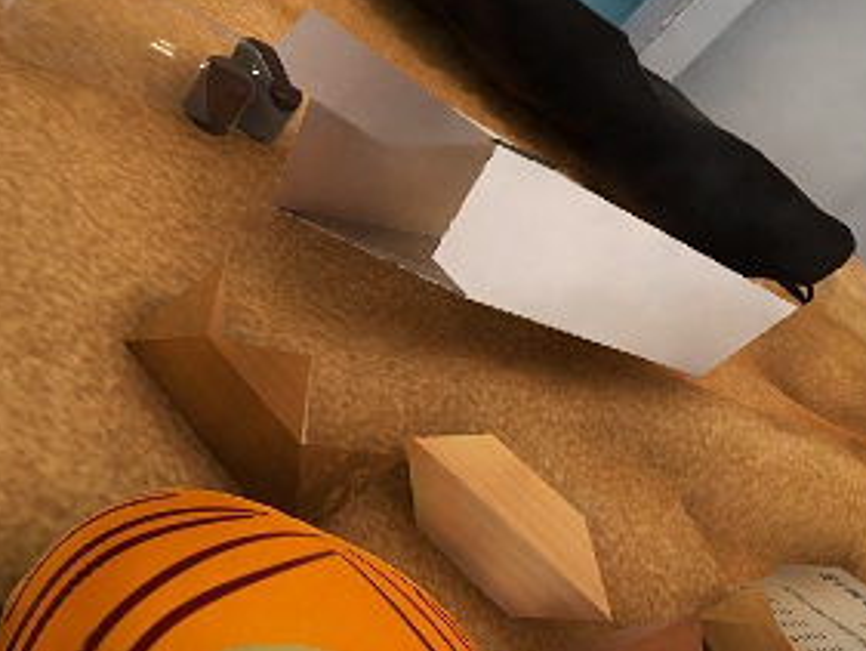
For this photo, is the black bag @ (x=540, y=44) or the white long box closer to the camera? the white long box
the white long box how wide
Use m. 0.038 meters
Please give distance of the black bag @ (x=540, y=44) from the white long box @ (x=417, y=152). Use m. 0.166 meters
